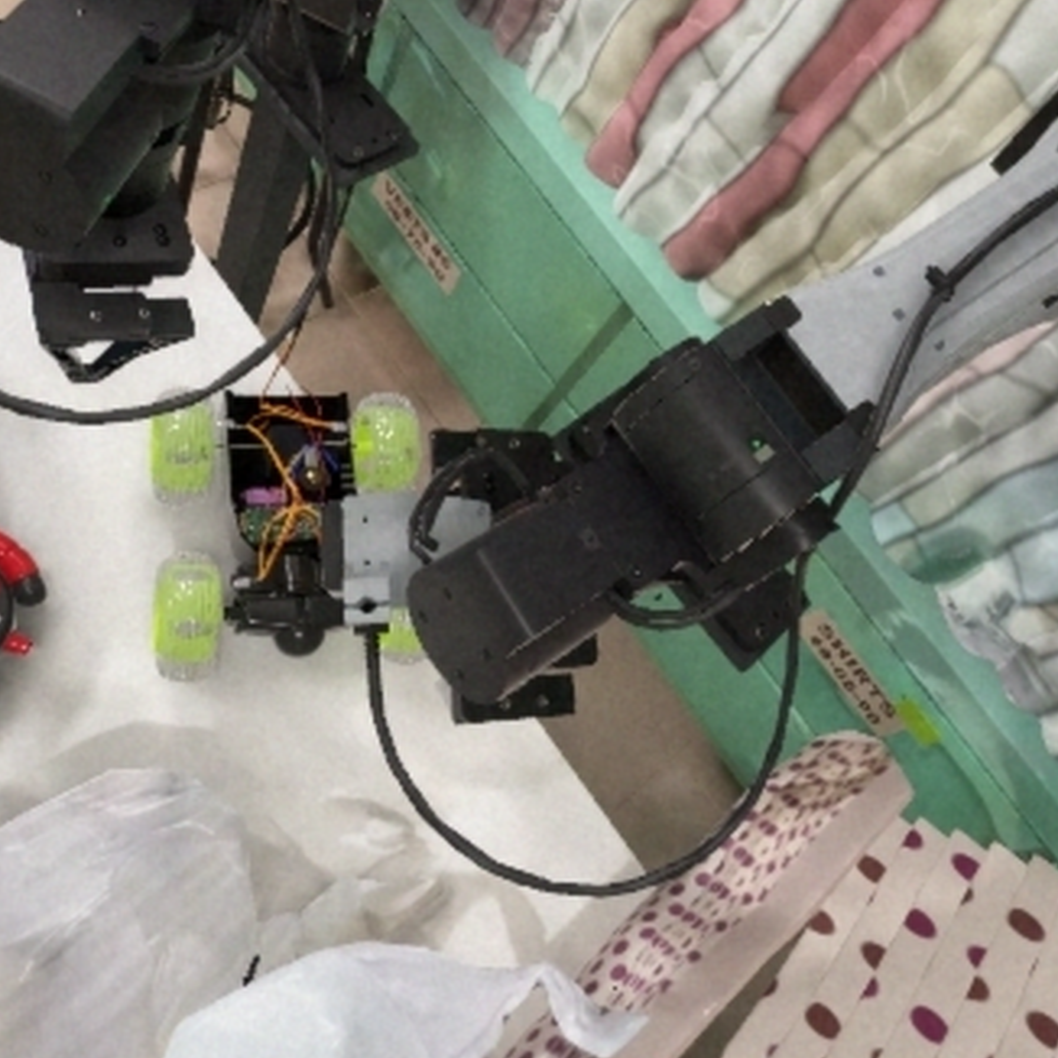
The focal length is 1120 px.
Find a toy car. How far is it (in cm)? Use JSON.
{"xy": [189, 602], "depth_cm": 58.6}
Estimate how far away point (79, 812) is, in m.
0.533
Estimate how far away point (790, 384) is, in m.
0.417
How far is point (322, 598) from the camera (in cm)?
63.9
